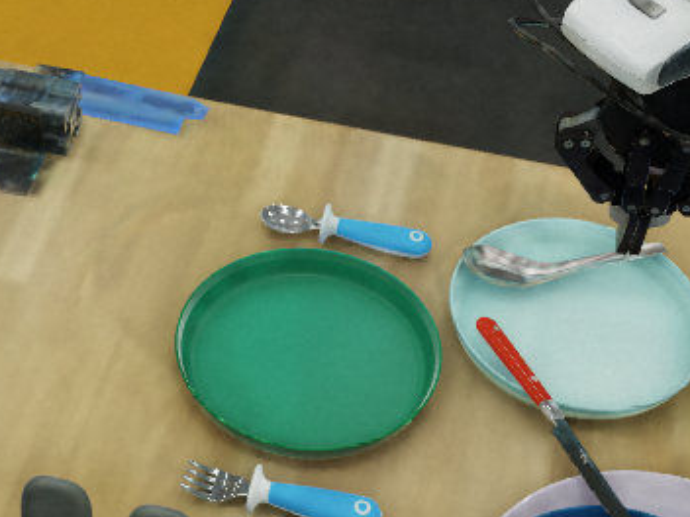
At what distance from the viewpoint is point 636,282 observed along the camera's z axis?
1062 mm

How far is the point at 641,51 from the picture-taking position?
0.731m

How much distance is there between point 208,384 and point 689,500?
0.325 meters

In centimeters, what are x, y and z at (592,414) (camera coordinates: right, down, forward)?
(16.7, 10.5, 95.1)

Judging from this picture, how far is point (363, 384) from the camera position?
3.171ft

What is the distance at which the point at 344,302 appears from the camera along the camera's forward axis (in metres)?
1.019

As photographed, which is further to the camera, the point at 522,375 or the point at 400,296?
the point at 400,296

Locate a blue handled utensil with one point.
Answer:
(295, 218)

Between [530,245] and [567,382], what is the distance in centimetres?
13.4

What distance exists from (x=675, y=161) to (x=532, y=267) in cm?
22.1

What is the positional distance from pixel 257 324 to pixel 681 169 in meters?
0.315

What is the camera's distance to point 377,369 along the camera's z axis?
0.978 meters

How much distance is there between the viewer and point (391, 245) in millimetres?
1050

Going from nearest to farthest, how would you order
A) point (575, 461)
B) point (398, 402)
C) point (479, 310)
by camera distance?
point (575, 461) < point (398, 402) < point (479, 310)

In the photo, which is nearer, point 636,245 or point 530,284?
point 636,245

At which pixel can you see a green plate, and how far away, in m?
(318, 359), 0.978 m

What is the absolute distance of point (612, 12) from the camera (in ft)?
2.451

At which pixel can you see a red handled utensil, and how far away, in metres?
[602,494], 0.886 metres

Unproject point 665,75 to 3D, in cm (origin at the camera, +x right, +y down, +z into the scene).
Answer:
(16.5, -9.4, 73.8)

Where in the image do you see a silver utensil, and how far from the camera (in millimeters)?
(477, 259), 1043 millimeters

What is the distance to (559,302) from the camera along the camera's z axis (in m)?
1.039
